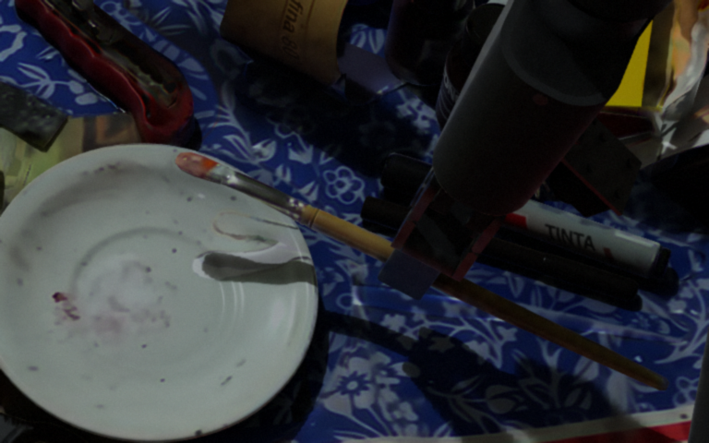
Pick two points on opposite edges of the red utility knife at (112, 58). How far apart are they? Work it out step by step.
True size ≈ 3.4 cm
Endpoints: (88, 83), (136, 36)
Size in pixels = √((136 - 88)² + (83 - 36)²) = 67 px
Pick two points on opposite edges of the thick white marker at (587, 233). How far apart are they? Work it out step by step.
True size ≈ 1.7 cm
Endpoints: (581, 254), (592, 220)
Size in pixels = √((592 - 581)² + (254 - 220)²) = 36 px
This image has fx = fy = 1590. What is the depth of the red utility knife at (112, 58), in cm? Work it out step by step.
Depth = focal length · true size / size in pixels = 1590 · 3.4 / 67 = 80.7 cm
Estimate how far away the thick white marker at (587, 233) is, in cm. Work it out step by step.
Depth = focal length · true size / size in pixels = 1590 · 1.7 / 36 = 75.1 cm
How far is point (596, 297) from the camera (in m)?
0.76
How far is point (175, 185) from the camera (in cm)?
75.2
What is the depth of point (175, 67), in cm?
78.9
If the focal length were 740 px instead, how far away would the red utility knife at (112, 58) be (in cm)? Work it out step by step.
Depth = focal length · true size / size in pixels = 740 · 3.4 / 67 = 37.6 cm
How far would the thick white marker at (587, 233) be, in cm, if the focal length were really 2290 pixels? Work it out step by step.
Depth = focal length · true size / size in pixels = 2290 · 1.7 / 36 = 108.1 cm
